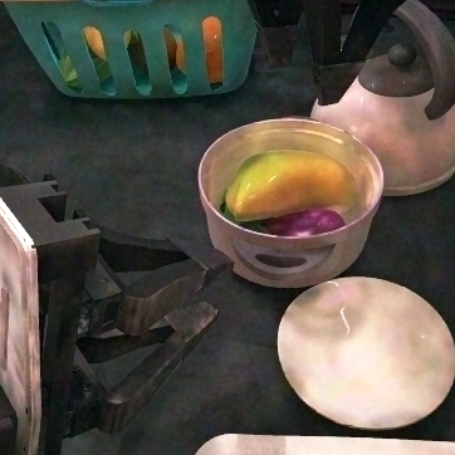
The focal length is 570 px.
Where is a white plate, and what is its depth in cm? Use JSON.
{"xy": [358, 347], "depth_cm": 33.8}
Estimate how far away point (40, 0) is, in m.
0.424
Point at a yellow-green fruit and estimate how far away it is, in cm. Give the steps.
Position in the image: (255, 184)
Edges: (227, 189), (354, 176)
Span in the image = √((354 - 227)² + (189 - 176)²) = 128 px
True span ≈ 8.5 cm
Depth = focal length · true span / span in the image = 570 · 8.5 / 128 = 37.9 cm
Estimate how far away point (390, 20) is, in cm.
62.6
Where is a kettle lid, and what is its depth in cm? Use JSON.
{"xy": [389, 79], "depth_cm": 40.6}
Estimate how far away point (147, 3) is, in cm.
42.5
